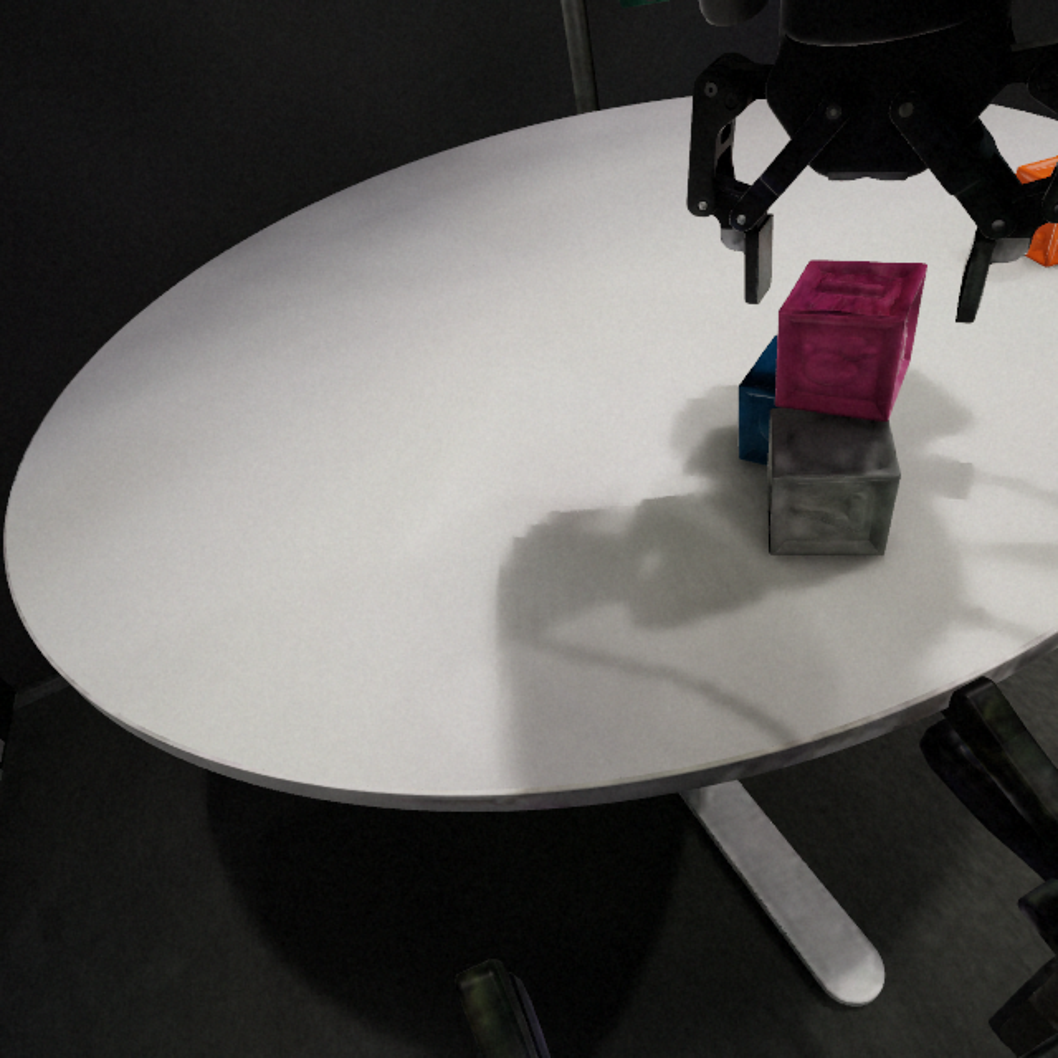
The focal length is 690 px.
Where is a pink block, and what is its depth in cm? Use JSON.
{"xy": [845, 309], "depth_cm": 31.7}
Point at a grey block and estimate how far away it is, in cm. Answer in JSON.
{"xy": [847, 490], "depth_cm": 32.2}
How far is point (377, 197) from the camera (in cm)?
92.5
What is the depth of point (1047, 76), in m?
0.23
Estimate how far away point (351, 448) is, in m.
0.51
